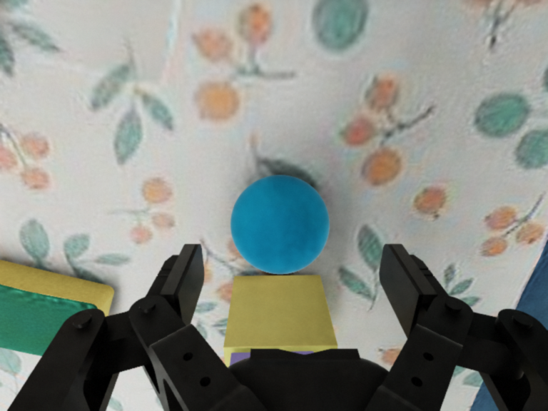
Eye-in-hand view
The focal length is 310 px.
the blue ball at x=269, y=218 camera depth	0.168 m
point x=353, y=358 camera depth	0.087 m
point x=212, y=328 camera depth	0.273 m
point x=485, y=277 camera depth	0.256 m
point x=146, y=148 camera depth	0.207 m
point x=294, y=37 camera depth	0.181 m
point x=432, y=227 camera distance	0.235 m
